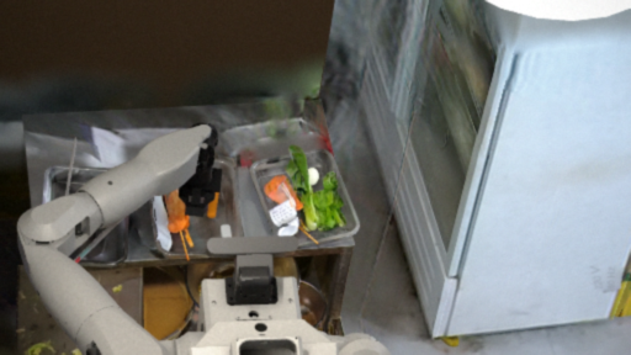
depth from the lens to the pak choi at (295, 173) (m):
4.5
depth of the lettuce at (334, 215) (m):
4.5
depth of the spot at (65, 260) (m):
3.8
